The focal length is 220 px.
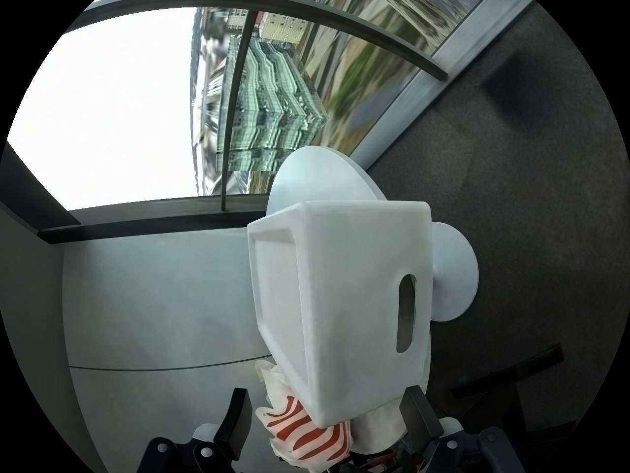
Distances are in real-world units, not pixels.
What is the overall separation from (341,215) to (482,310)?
97.9 cm

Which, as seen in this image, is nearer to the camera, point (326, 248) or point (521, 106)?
point (326, 248)

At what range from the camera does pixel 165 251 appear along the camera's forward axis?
137.9 centimetres

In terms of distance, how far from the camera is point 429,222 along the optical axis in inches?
9.56

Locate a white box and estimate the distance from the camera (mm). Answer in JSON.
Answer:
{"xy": [321, 293], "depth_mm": 188}

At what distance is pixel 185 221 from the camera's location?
1524mm

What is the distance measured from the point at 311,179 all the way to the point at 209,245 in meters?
1.27

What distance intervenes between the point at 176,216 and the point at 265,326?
1473mm

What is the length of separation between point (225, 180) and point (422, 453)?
1554 mm

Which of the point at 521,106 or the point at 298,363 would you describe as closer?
the point at 298,363

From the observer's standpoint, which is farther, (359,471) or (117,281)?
(117,281)

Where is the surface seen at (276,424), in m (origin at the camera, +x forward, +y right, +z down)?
(0.345, -0.081, 0.393)

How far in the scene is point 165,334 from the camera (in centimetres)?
118.0

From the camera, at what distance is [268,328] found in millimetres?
434

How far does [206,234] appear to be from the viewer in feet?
5.08

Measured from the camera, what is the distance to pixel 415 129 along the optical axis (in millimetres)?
1030

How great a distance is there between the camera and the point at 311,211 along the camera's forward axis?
18.4 centimetres

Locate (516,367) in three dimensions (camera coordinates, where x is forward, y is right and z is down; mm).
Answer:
(492, 769, 498)
